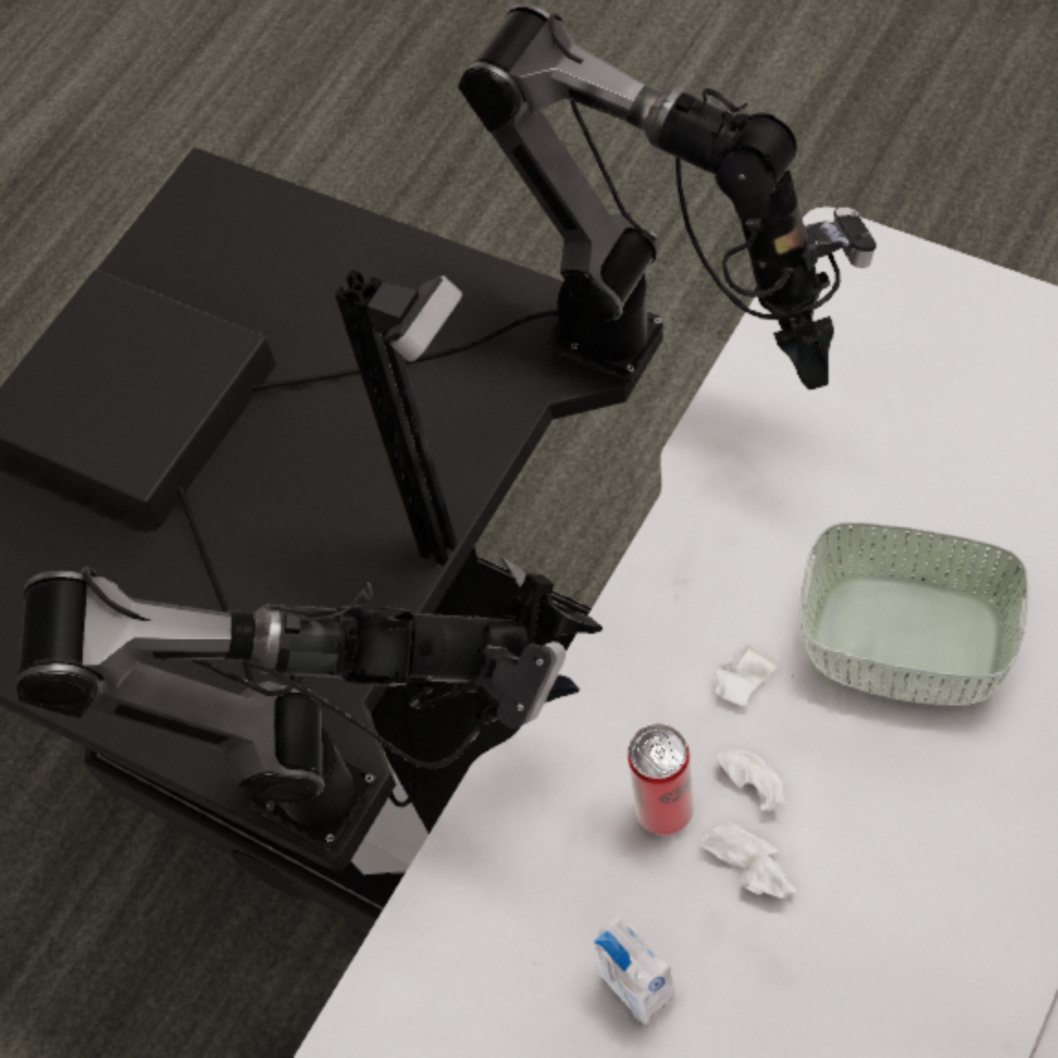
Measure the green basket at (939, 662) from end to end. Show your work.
True size ≈ 21.8 cm
Opposite edges: (800, 596), (1024, 633)
Apparent size = √((1024 − 800)² + (633 − 596)²) = 227 px
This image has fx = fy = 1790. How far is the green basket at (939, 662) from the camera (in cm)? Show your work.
Distance = focal length × true size / apparent size = 1790 × 21.8 / 227 = 171.9 cm
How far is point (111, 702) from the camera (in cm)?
149.0
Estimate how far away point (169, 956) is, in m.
2.491
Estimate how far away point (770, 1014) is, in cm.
163.6
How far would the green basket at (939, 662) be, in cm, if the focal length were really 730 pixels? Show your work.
Distance = focal length × true size / apparent size = 730 × 21.8 / 227 = 70.1 cm
